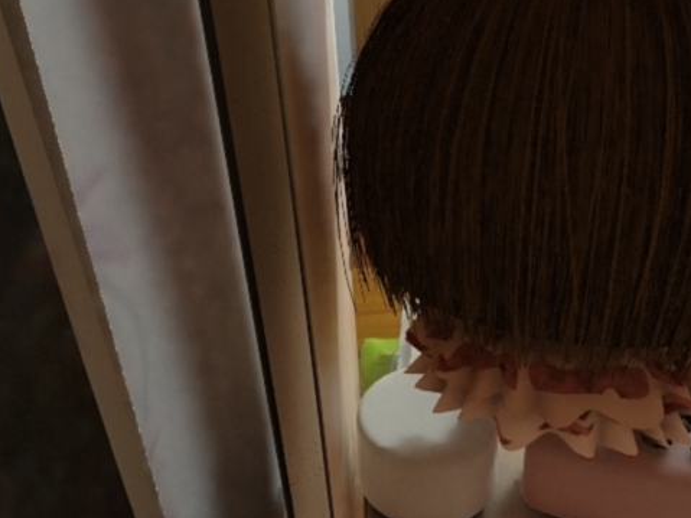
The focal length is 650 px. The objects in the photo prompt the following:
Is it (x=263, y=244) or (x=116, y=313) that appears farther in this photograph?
(x=116, y=313)

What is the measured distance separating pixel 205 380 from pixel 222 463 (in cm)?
9.6

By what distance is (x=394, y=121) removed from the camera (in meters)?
0.21

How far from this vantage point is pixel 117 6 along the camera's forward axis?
38.7 cm

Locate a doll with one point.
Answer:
[654,119]

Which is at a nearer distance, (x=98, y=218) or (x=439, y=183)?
(x=439, y=183)

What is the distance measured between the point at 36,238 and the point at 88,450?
8.81 inches

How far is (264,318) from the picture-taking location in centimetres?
21.0

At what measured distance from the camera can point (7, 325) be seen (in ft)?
1.72

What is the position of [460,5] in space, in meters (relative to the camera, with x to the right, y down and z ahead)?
(0.033, -0.073, 0.187)

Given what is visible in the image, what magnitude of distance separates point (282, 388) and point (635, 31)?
0.16 m

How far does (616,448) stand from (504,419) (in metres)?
0.04

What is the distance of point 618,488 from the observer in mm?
291

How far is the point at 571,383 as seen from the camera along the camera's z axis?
0.773 ft

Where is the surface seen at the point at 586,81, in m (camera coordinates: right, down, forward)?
(0.064, -0.048, 0.173)

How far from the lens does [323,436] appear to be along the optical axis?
0.698 feet

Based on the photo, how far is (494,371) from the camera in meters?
0.25

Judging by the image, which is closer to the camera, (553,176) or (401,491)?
(553,176)
